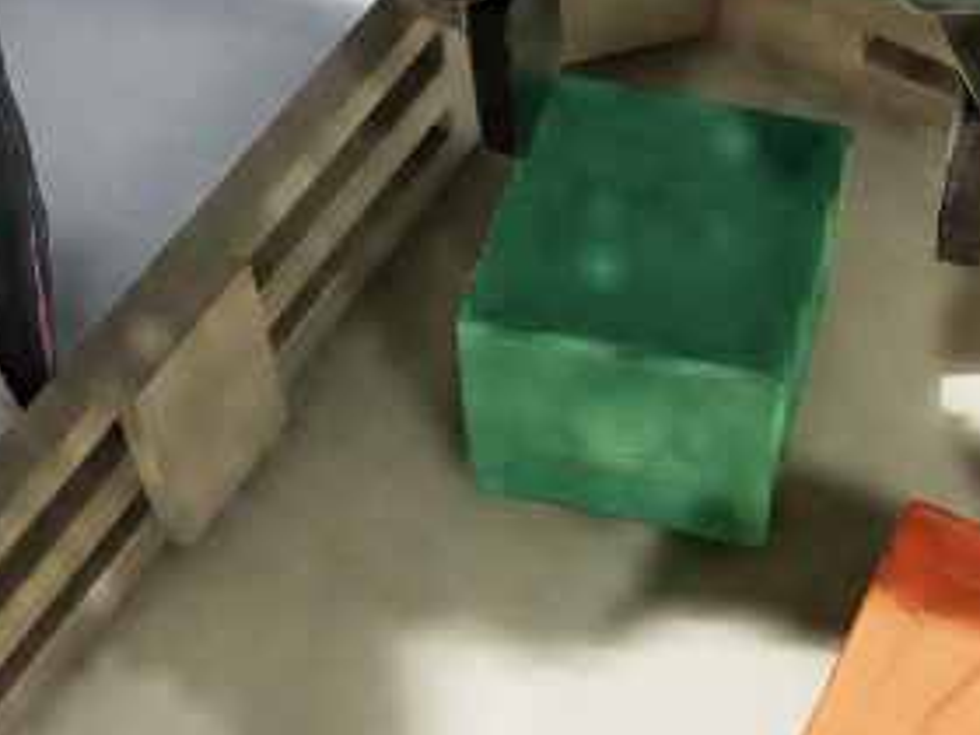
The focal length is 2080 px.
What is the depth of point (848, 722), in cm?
28.8
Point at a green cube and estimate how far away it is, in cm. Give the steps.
Location: (621, 299)
Opposite edges: (599, 513), (685, 97)
Span in the image = sqrt((685 - 599)^2 + (513 - 97)^2) = 425 px
Real span ≈ 7.4 cm
Distance from the camera = focal length * real span / span in the image = 2080 * 7.4 / 425 = 36.2 cm
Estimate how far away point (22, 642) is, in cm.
33.7
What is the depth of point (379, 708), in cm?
34.3
